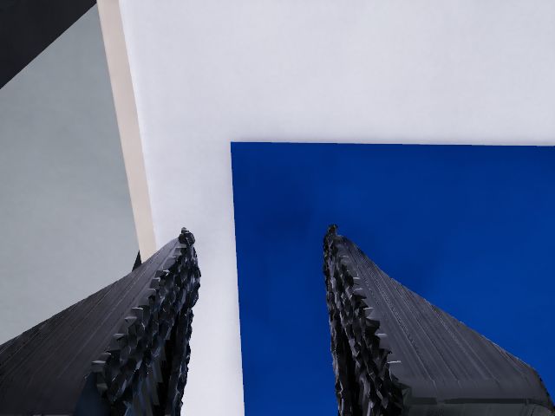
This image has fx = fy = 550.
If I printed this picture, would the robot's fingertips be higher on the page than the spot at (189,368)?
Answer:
yes
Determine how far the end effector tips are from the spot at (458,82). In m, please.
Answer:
0.067
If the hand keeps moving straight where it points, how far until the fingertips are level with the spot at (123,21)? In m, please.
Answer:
0.015
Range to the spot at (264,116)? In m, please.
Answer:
0.144
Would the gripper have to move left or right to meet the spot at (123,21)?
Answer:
left
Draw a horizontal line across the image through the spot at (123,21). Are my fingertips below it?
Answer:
yes
